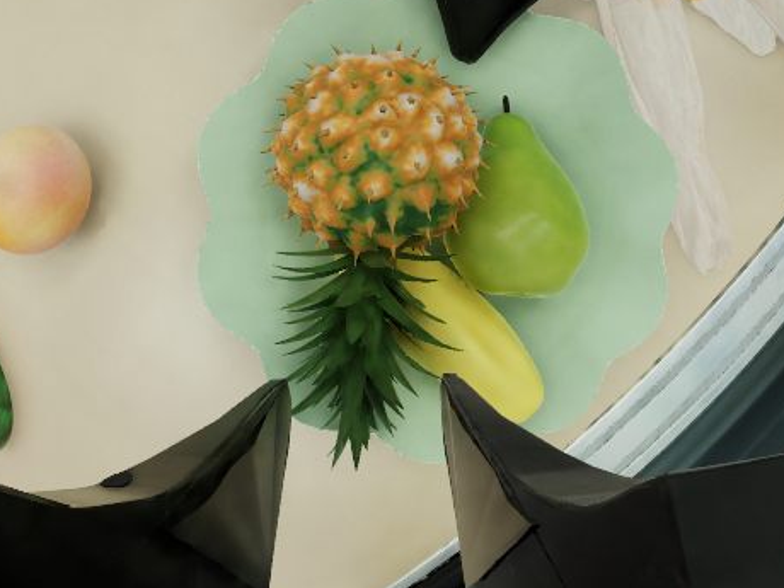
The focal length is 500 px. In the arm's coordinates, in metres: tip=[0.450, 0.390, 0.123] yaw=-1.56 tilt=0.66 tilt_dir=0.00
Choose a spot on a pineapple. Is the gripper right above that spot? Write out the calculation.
Pineapple: at (357, 178)
Spot straight below the gripper: (367, 321)
Offset right in the picture ≈ -0.001 m
Offset up in the picture ≈ 0.055 m
Picture right, in the arm's axes = (cos(yaw), sin(yaw)) = (cos(-1.56), sin(-1.56)) = (0.011, -1.000)
Picture up, in the arm's axes = (-sin(yaw), cos(yaw)) = (1.000, 0.011)
Move = offset right × picture right + offset up × picture up = -0.001 × (0.011, -1.000) + 0.055 × (1.000, 0.011) = (0.055, 0.002) m
New position = tip + move = (0.450, 0.390) + (0.055, 0.002) = (0.505, 0.392) m
Distance to move = √(0.055² + 0.002²) = 0.055 m
Lined up (within 0.02 m)? 0.055 ≥ 0.02, so no
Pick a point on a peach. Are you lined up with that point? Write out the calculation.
Peach: at (40, 178)
Spot straight below the gripper: (367, 321)
Offset right in the picture ≈ -0.167 m
Offset up in the picture ≈ 0.078 m
Picture right, in the arm's axes = (cos(yaw), sin(yaw)) = (cos(-1.56), sin(-1.56)) = (0.011, -1.000)
Picture up, in the arm's axes = (-sin(yaw), cos(yaw)) = (1.000, 0.011)
Move = offset right × picture right + offset up × picture up = -0.167 × (0.011, -1.000) + 0.078 × (1.000, 0.011) = (0.076, 0.168) m
New position = tip + move = (0.450, 0.390) + (0.076, 0.168) = (0.526, 0.558) m
Distance to move = √(0.076² + 0.168²) = 0.184 m
Lined up (within 0.02 m)? 0.184 ≥ 0.02, so no
